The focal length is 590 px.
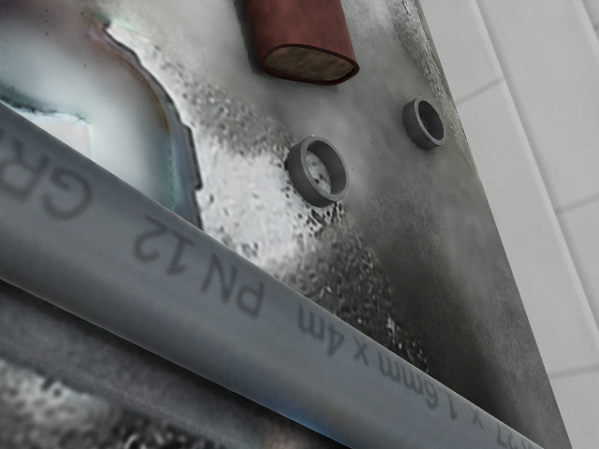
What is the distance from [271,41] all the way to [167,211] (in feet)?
0.274

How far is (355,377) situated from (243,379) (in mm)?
26

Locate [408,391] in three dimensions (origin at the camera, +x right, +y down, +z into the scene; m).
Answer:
(0.026, 0.040, 0.141)

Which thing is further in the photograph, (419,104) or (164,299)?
(419,104)

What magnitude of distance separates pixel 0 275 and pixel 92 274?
0.60 inches

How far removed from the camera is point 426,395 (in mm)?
146

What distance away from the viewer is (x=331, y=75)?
204 millimetres

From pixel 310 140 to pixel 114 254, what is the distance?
95 mm

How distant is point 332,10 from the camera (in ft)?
0.646

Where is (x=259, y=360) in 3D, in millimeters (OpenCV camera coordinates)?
(-8, 27, 118)

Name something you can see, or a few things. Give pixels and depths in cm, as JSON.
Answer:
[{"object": "pipe ring", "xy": [433, 126], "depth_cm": 25.8}, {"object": "long gray pipe", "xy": [386, 401], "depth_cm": 13.6}]

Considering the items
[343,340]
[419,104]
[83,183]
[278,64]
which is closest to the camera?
[83,183]

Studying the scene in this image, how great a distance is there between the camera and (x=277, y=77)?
0.632 ft

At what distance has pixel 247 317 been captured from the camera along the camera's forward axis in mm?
115

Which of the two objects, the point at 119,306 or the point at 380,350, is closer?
the point at 119,306

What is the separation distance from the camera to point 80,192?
9.8 centimetres

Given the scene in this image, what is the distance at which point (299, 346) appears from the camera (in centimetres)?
12.2

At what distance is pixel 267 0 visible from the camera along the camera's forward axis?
7.00 inches
